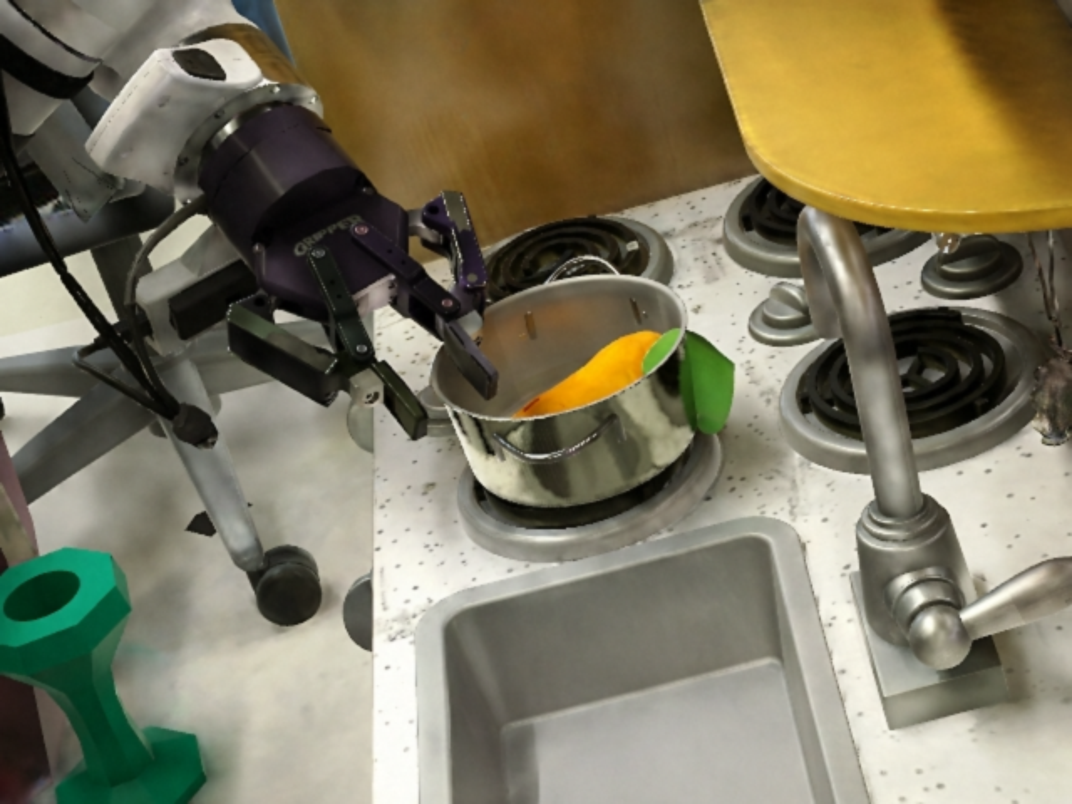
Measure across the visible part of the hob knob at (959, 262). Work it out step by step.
Physical size ≈ 3.5 cm
Edges: (936, 270), (1001, 248)
Apparent size = √((1001 − 936)² + (270 − 248)²) = 69 px
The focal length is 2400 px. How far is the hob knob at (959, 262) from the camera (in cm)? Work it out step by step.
Depth = focal length × physical size / apparent size = 2400 × 3.5 / 69 = 121.7 cm
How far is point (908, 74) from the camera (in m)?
0.930
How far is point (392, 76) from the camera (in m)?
1.390
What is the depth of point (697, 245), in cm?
138.1
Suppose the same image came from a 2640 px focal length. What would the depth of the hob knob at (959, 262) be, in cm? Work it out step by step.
Depth = focal length × physical size / apparent size = 2640 × 3.5 / 69 = 133.9 cm
